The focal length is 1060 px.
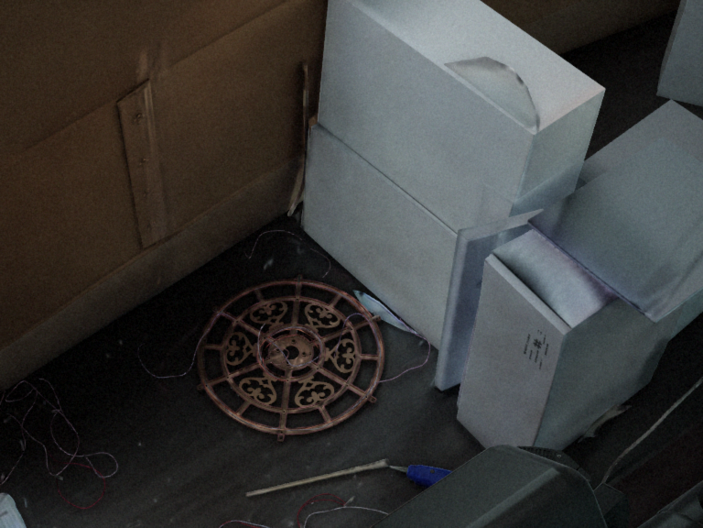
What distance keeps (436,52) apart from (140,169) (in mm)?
379

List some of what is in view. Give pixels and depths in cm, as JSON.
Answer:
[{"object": "reddish lattice disc", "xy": [304, 361], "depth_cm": 149.6}, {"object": "narrow white box", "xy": [559, 344], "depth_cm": 114.4}, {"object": "thin stick", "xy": [308, 480], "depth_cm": 137.9}]

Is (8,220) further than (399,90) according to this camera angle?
No

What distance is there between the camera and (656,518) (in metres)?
0.83

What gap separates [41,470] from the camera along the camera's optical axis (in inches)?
54.49

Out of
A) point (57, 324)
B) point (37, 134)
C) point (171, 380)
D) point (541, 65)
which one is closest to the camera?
point (37, 134)

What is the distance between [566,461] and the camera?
4.005 ft

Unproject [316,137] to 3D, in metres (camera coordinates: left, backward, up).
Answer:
(0.049, -1.480, 0.176)

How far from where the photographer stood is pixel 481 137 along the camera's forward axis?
1231 millimetres

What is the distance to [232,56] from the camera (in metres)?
1.28

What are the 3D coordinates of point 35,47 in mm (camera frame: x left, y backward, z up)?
(308, -1034, 211)

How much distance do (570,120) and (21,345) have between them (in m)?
0.73

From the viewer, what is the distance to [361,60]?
133.7cm

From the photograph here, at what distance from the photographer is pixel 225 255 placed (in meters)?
1.62

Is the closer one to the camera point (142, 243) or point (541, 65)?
point (541, 65)

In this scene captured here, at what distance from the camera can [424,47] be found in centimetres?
125.0

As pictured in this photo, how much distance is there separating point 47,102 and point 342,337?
23.49 inches

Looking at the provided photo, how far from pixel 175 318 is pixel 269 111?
34.7 centimetres
